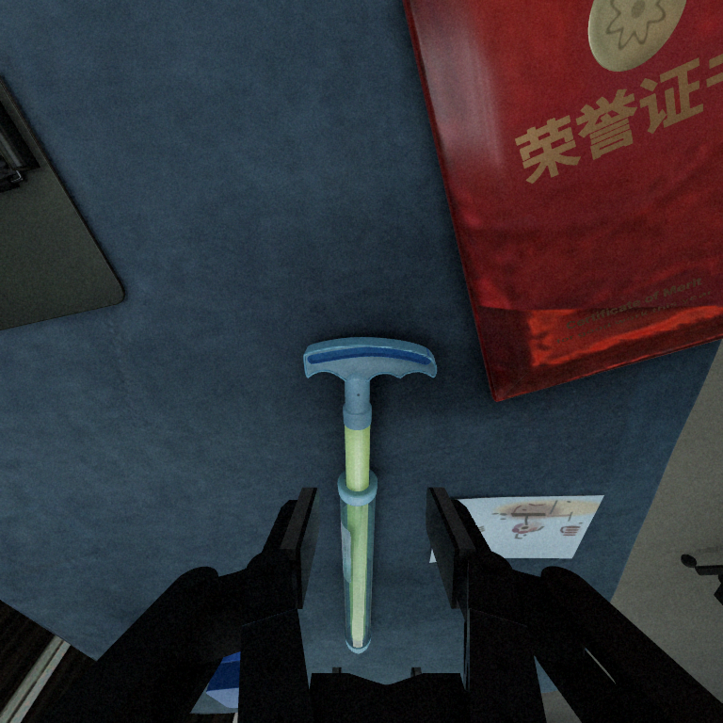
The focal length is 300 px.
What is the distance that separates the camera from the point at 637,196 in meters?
0.139

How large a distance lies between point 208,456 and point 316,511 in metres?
0.151

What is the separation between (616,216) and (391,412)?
0.163 meters

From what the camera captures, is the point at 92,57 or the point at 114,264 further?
the point at 114,264

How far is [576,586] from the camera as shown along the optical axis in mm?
78

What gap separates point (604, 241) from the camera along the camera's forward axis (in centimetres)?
14.8

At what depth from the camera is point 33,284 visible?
0.550ft

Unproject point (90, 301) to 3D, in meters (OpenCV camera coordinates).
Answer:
(-0.157, -0.035, 0.172)

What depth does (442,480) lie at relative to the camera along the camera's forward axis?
0.248 meters

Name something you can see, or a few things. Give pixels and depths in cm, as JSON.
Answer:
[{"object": "long yellow-green toy", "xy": [400, 360], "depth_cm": 16.9}]

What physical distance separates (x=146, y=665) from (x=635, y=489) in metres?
0.341

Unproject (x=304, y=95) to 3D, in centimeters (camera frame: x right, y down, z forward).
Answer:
(-2.5, -11.7, 13.1)

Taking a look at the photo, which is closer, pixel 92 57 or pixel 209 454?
pixel 92 57

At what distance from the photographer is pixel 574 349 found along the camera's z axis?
17.7 centimetres

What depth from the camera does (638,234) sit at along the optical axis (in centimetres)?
14.7

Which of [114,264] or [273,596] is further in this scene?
[114,264]

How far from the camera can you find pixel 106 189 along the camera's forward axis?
148 mm

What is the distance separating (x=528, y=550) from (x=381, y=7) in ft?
1.317
